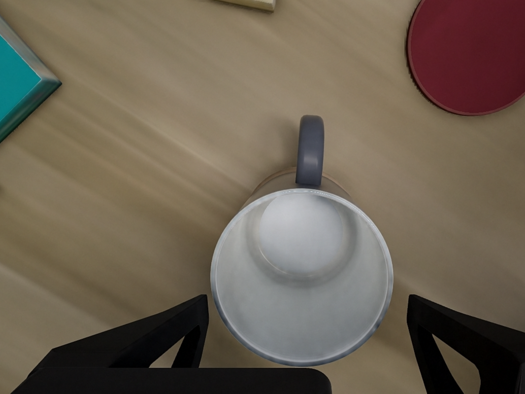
To fit around the cup, the fingers should spread 3.0 inches.
The cup has a depth from the camera of 9.6 inches.
